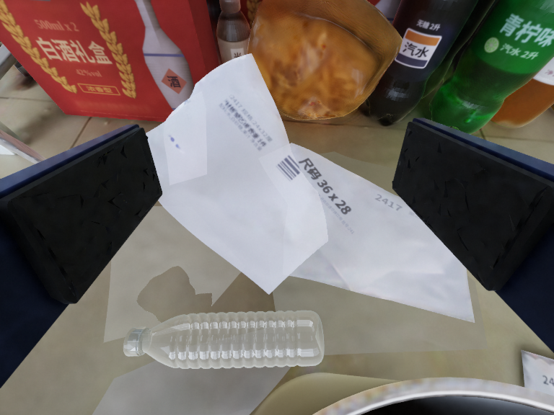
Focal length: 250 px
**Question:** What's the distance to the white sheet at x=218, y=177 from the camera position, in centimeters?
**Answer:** 34.7

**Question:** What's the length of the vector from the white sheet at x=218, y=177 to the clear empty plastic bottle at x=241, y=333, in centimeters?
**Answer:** 20.0

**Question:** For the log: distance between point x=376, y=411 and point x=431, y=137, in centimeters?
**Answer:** 34.2

